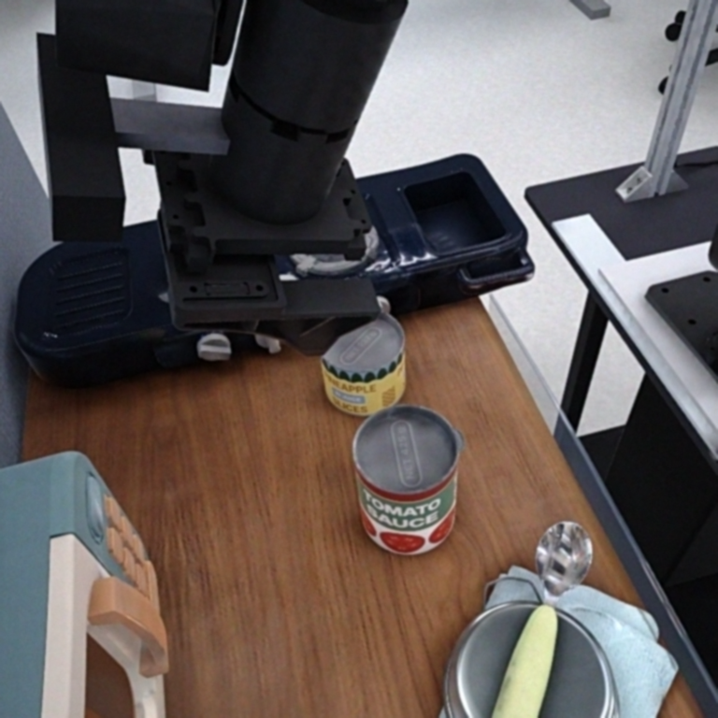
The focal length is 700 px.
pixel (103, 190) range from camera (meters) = 0.254
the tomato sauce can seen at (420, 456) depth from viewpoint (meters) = 0.436
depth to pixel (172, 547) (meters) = 0.491
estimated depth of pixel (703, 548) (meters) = 0.867
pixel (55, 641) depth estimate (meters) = 0.299
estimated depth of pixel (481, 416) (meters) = 0.545
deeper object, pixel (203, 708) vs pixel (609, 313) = pixel (609, 313)
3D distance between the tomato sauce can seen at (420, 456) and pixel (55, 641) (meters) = 0.226
